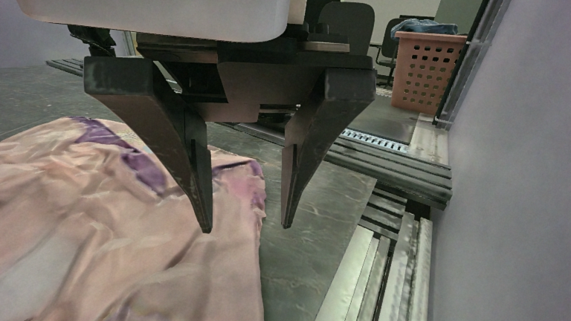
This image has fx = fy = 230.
Prompt: Estimate depth: the surface at column 125, row 182.
(A) 19 in (B) 11 in (C) 7 in
Response: B

Prompt: Give me the direct distance from the surface at column 44, row 39 to the surface at column 274, row 236.
(A) 98 in (B) 45 in
Response: B

Prompt: Which of these is closer to the viewer: the surface at column 285, row 155 or the surface at column 44, row 39?
(A) the surface at column 285, row 155 (B) the surface at column 44, row 39
Response: A

